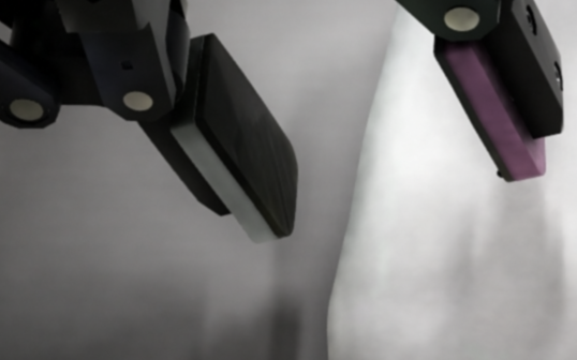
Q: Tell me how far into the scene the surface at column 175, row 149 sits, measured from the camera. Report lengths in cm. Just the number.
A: 32.7
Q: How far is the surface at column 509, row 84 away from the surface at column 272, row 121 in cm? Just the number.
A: 5.3
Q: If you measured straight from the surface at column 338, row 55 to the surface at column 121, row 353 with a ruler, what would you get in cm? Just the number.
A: 8.7
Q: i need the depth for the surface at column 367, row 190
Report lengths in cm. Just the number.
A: 34.6
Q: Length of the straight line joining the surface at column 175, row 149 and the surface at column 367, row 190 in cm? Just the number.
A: 4.0
